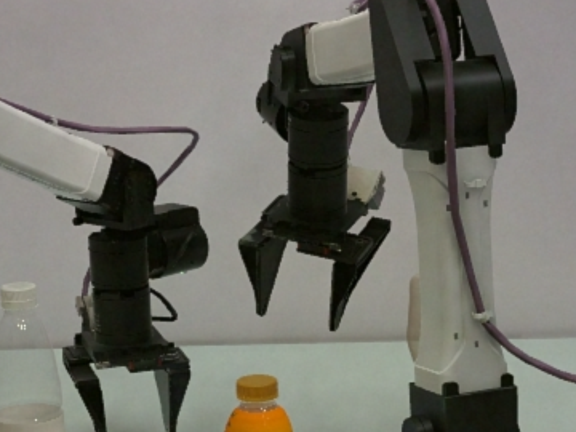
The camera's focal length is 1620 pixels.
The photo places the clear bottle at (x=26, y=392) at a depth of 1.44m.
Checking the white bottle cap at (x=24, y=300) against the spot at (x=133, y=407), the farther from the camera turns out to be the spot at (x=133, y=407).
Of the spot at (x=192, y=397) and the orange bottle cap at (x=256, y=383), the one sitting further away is the spot at (x=192, y=397).
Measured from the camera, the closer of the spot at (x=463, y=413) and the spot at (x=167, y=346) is the spot at (x=463, y=413).
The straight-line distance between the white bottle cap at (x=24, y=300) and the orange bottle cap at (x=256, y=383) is 0.23m.
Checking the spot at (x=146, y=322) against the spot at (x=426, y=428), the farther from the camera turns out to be the spot at (x=146, y=322).
